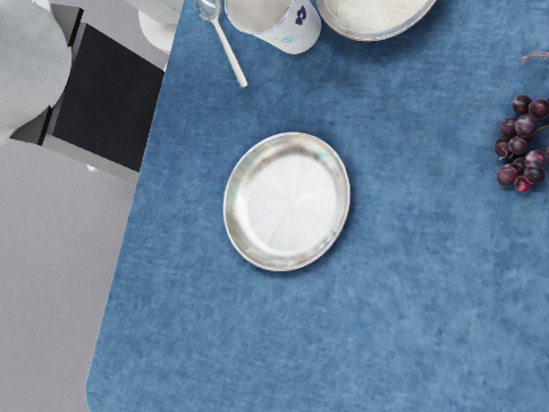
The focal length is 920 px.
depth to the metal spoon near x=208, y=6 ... 101.7 centimetres
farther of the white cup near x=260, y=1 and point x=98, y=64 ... point x=98, y=64
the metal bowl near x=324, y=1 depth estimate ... 90.9 centimetres
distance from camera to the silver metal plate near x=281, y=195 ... 92.6 centimetres
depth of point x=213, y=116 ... 98.4 centimetres
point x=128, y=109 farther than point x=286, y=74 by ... 24.0 centimetres
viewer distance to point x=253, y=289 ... 91.8 centimetres
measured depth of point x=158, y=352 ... 95.2 centimetres
